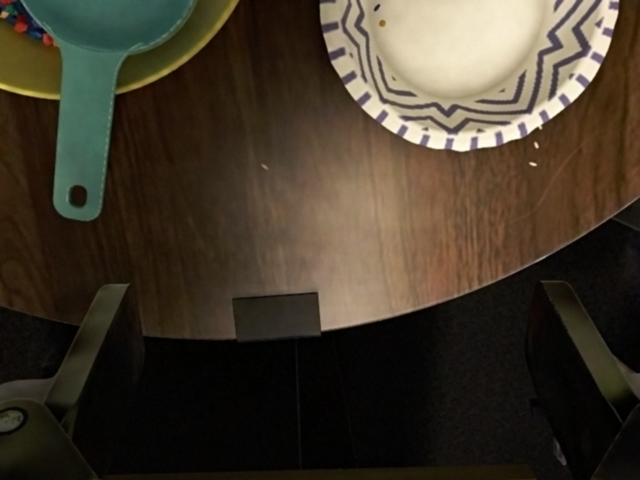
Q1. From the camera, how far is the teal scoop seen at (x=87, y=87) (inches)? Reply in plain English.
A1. Depth: 10.9 inches.

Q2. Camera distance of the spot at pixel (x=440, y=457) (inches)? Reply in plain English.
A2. Estimated at 64.2 inches.

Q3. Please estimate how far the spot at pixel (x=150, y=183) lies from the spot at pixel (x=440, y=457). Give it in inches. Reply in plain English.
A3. It comes to 57.3 inches.

